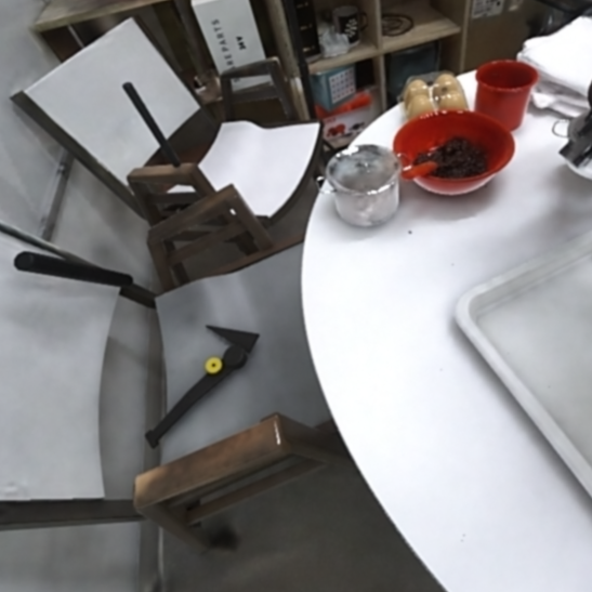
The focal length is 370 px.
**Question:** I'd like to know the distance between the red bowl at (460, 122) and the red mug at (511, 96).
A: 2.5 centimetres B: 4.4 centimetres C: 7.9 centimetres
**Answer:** C

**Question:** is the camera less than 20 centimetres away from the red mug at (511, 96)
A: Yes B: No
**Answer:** B

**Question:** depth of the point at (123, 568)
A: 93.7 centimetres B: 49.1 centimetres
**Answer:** A

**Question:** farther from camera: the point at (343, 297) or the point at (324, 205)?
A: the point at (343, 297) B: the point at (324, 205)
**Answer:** B

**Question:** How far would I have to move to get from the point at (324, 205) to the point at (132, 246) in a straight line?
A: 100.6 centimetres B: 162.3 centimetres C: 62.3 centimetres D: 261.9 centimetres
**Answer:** A

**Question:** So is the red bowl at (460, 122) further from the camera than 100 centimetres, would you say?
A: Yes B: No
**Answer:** B

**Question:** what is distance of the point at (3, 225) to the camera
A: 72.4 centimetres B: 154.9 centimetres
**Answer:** A

